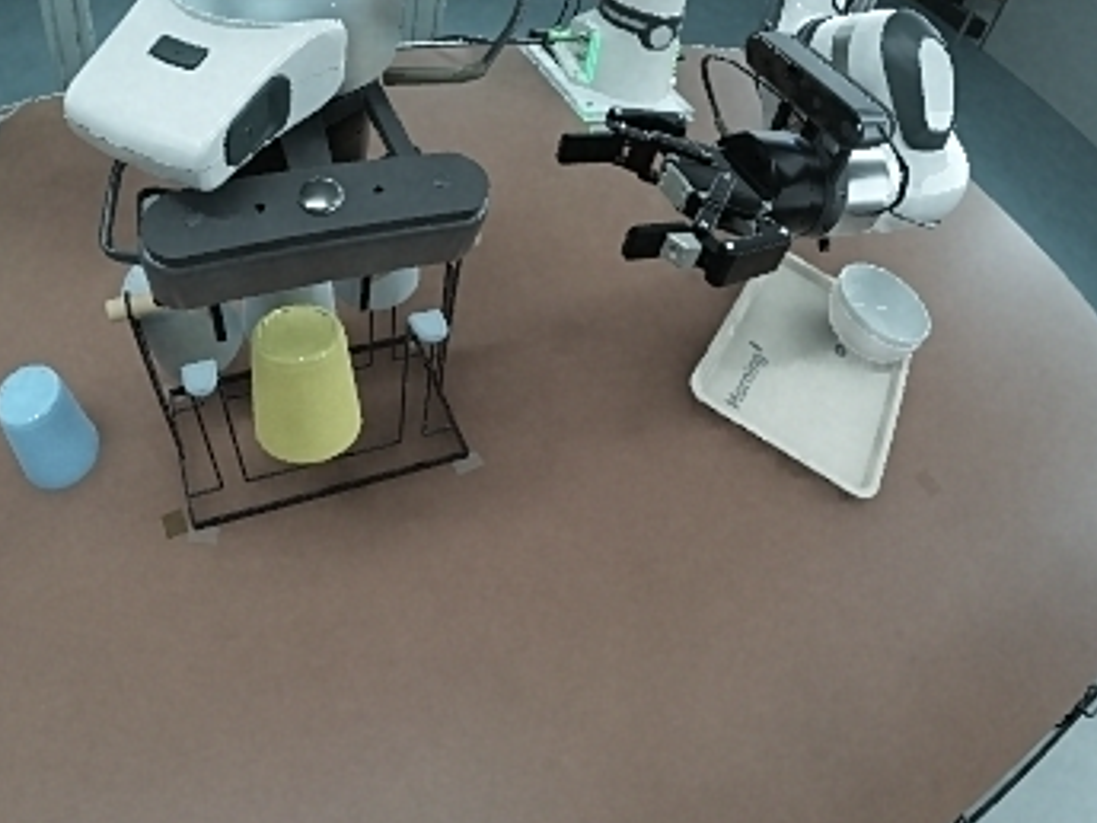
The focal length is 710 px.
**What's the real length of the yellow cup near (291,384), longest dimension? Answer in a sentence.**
Along its longest axis, the yellow cup near (291,384) measures 4 inches.

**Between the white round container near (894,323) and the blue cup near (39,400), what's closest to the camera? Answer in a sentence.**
Of the white round container near (894,323) and the blue cup near (39,400), the one in front from the camera's view is the blue cup.

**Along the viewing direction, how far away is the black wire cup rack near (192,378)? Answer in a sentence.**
The camera is separated from the black wire cup rack near (192,378) by 15 inches.

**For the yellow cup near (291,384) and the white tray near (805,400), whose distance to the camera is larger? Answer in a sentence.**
In terms of distance to the camera, between the yellow cup near (291,384) and the white tray near (805,400) the larger belongs to the white tray.

